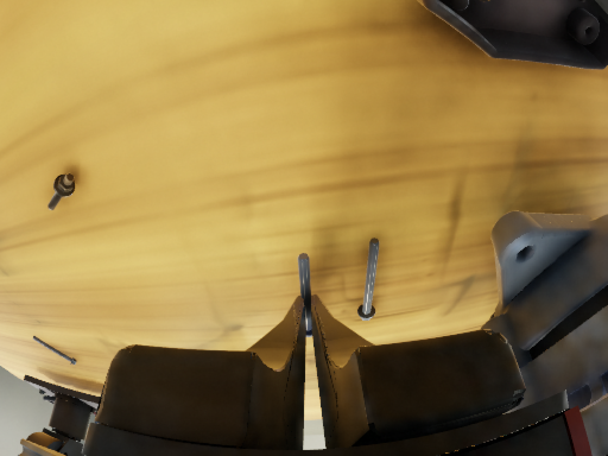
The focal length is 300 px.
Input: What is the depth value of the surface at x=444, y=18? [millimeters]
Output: about 57mm
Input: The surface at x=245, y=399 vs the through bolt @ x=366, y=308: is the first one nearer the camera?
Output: yep
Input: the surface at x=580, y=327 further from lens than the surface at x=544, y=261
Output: nope
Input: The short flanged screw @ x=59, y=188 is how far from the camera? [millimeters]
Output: about 101mm
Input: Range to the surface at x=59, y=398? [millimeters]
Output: about 297mm
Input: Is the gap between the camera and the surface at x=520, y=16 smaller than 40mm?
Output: nope
